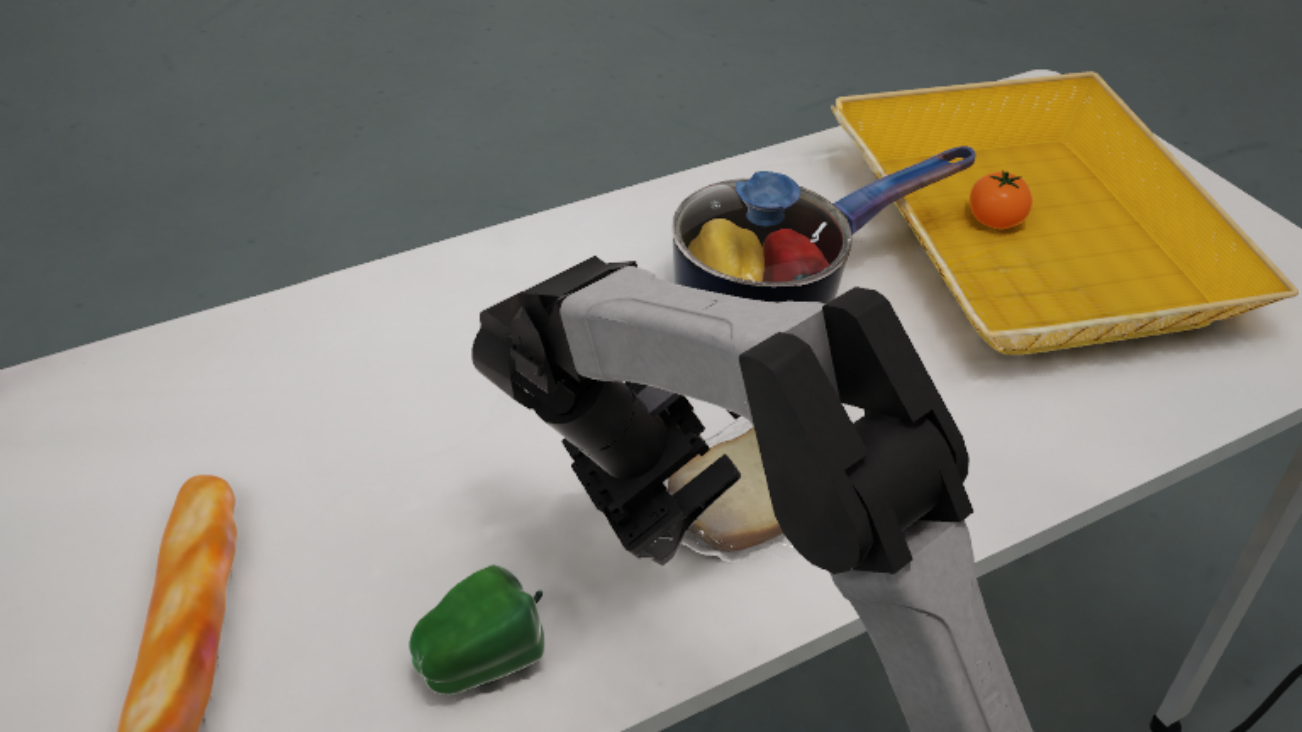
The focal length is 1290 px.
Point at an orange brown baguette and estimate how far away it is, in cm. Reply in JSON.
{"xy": [204, 512], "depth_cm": 101.9}
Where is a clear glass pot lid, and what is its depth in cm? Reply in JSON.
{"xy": [758, 219], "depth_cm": 120.9}
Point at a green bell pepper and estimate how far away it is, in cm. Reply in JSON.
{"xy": [500, 643], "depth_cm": 90.8}
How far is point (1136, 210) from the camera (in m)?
1.41
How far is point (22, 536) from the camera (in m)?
1.03
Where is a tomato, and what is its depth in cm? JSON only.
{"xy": [1006, 195], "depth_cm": 135.0}
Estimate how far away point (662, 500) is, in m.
0.95
